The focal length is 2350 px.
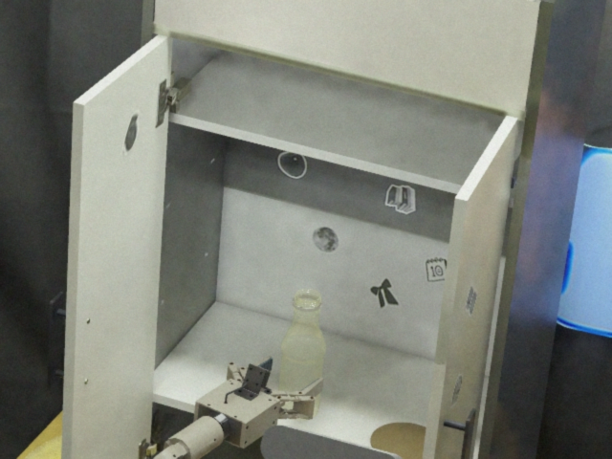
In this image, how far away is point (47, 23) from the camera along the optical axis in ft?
11.661

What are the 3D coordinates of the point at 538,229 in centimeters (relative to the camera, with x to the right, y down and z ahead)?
(29.8, -0.1, 301.4)

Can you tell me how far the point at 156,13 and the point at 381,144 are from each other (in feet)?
1.100

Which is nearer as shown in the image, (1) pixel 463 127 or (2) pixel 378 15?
(2) pixel 378 15

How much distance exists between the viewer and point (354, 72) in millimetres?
2902

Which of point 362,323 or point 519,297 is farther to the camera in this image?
point 362,323

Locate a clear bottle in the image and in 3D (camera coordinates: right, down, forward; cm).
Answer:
(293, 377), at (-1.8, 20.1, 319.3)

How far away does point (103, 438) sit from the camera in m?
3.128

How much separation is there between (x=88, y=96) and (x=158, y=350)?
0.593 metres

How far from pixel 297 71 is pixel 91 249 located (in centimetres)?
45.2

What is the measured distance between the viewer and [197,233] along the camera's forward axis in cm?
334.0

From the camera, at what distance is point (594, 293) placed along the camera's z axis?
3.451 m

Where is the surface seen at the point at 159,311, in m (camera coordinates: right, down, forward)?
(-0.204, 0.114, 3.269)

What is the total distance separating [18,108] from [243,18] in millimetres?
766

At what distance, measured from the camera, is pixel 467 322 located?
2.832 m

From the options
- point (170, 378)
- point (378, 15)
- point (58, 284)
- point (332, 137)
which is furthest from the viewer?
point (58, 284)

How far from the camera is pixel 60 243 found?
12.172ft

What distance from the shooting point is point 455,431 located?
2.930m
